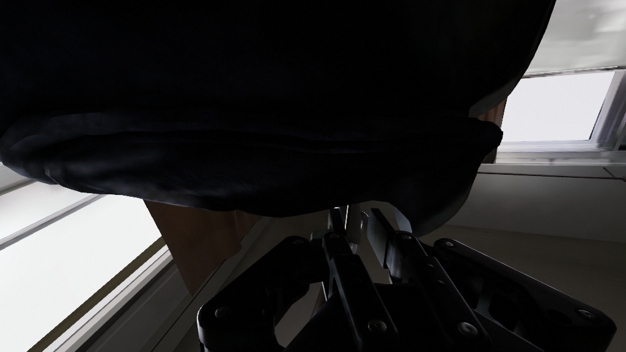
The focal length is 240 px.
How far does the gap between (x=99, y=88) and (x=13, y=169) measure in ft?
0.118

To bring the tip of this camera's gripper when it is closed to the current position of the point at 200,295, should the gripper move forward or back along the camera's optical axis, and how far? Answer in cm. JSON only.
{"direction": "forward", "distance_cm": 123.0}

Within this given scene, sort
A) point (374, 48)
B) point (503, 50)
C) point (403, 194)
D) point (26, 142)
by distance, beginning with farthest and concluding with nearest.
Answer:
point (503, 50), point (403, 194), point (374, 48), point (26, 142)

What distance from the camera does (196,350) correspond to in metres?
1.324

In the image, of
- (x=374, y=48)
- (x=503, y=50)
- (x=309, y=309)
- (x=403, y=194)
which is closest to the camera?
(x=374, y=48)

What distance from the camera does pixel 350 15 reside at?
0.261 feet

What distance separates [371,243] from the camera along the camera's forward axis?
6.32 inches

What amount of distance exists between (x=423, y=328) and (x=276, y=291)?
0.054 m

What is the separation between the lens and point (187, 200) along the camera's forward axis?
0.098 meters

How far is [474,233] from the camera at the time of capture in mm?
1735

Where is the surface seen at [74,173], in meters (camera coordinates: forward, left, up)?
(0.073, 0.071, 0.001)

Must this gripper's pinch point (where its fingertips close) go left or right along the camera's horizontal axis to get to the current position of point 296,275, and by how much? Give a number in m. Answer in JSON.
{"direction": "left", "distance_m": 0.036}

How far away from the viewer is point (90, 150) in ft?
0.231

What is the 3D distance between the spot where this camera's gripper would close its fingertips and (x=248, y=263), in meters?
1.813

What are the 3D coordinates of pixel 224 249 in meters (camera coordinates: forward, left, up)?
(1.209, 0.436, -0.361)

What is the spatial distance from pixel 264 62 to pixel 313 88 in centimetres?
1.5

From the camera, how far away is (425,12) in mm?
107

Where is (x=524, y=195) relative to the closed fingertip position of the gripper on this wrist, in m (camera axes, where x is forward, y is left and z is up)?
(1.348, -1.285, -0.088)

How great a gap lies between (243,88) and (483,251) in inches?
82.94

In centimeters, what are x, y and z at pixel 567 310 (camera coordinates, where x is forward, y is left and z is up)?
(8.1, -8.4, -4.5)

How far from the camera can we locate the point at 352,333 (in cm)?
7.1

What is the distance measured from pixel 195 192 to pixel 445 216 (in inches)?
5.23

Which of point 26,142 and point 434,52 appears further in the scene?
point 434,52

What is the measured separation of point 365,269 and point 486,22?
0.521 ft

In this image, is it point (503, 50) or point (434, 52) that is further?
point (503, 50)

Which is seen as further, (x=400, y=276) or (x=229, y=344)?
(x=400, y=276)

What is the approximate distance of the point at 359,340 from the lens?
0.066 metres
